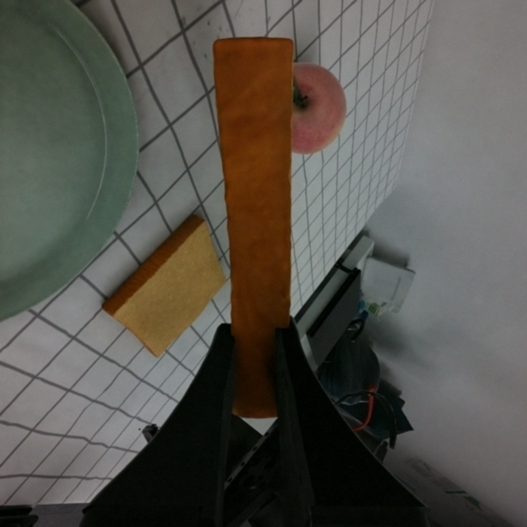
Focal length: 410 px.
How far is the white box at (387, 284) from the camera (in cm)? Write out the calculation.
Actual span ≈ 14.1 cm
Edge pixels: (362, 275), (407, 292)
Span in the image = sqrt((407 - 362)^2 + (292 - 275)^2) = 48 px
Depth = focal length * actual span / span in the image = 410 * 14.1 / 48 = 120.4 cm
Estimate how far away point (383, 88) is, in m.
0.595
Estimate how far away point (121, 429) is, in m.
0.470
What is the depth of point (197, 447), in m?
0.086
